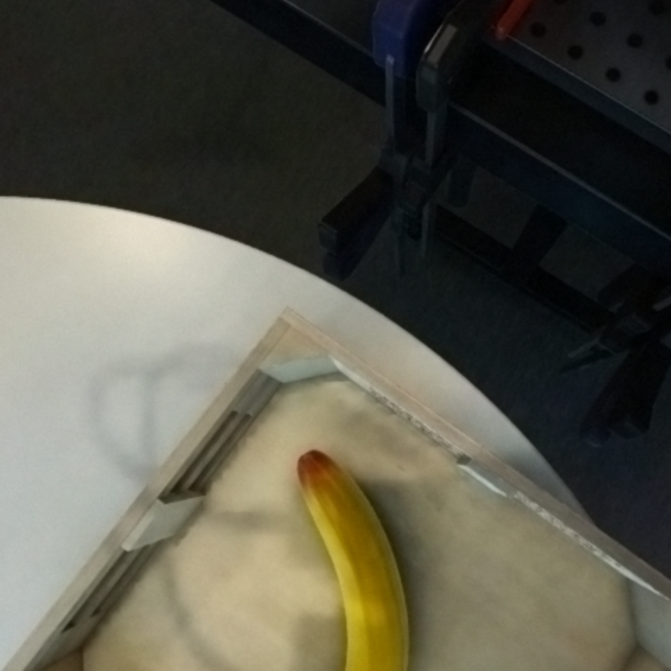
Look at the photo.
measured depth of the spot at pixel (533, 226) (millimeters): 722
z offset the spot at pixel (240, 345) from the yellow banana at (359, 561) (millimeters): 88
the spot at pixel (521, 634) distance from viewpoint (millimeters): 227
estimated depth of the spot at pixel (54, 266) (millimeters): 349
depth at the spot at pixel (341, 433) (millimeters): 280
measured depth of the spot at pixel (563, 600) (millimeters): 228
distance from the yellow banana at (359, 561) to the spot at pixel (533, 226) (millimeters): 672
